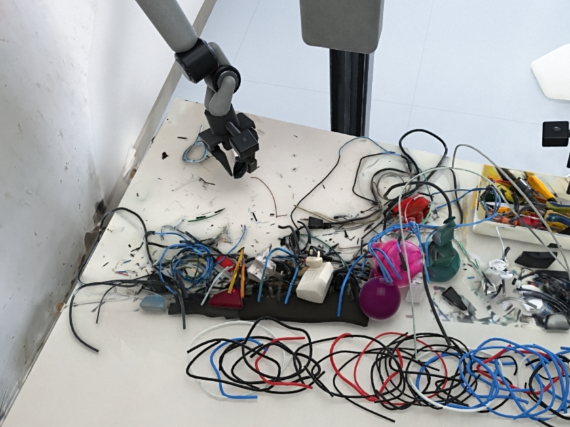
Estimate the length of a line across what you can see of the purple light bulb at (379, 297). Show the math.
True size ≈ 7.9 cm
Edge pixels: (363, 286), (397, 311)
Size in pixels = √((397 − 363)² + (311 − 286)²) = 42 px
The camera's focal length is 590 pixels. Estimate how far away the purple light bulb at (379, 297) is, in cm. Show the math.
Depth = focal length × true size / size in pixels = 590 × 7.9 / 42 = 111.0 cm
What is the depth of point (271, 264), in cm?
114.6
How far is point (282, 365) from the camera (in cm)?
108.1
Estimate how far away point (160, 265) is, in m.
1.169
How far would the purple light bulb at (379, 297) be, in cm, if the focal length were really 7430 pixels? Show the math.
Depth = focal length × true size / size in pixels = 7430 × 7.9 / 42 = 1397.5 cm
